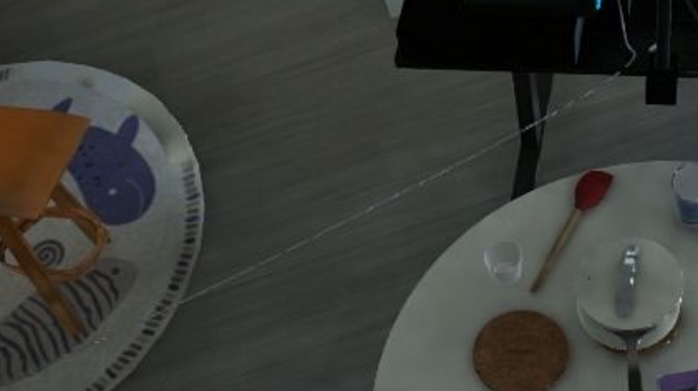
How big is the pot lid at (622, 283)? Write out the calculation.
Actual size ≈ 20.1 cm
Opposite edges: (573, 283), (682, 283)
Size in pixels = 682 − 573 = 109 px
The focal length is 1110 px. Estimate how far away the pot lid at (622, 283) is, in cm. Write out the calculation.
Depth = focal length × actual size ÷ size in pixels = 1110 × 20.1 ÷ 109 = 204.7 cm
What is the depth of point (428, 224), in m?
3.323
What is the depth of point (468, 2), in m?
2.500
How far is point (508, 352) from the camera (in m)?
2.200
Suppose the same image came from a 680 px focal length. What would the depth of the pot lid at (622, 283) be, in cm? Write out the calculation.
Depth = focal length × actual size ÷ size in pixels = 680 × 20.1 ÷ 109 = 125.4 cm
